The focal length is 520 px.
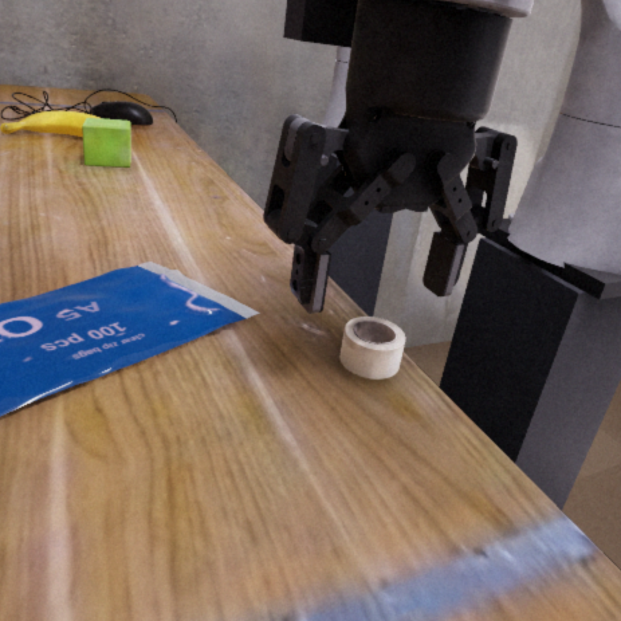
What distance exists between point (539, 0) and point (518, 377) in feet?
4.786

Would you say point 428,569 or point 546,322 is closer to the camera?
point 428,569

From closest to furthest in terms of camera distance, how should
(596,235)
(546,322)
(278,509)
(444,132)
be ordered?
(278,509) < (444,132) < (596,235) < (546,322)

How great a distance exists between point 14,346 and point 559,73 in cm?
188.1

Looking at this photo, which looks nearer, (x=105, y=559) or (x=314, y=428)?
(x=105, y=559)

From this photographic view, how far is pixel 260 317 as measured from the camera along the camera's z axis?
38.3 centimetres

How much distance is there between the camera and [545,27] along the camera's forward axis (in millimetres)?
1560

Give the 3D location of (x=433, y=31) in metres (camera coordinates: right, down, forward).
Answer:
(0.053, -0.120, 0.213)

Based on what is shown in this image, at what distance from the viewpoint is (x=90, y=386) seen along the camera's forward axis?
29.7 centimetres

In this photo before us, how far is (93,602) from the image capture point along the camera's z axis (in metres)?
0.198

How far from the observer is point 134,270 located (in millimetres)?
418

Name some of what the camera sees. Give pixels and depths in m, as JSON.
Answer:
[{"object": "green block", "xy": [107, 150], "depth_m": 0.650}, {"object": "blue plastic bag", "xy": [137, 319], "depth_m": 0.350}, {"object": "yellow banana", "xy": [46, 124], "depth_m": 0.759}]

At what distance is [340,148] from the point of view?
0.251 meters

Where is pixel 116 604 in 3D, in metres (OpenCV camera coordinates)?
(-0.070, 0.104, 0.199)

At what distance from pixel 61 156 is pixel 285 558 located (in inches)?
25.01

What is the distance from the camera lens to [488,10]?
218mm

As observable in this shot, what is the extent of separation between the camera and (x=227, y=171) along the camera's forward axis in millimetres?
1396

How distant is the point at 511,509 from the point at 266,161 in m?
1.294
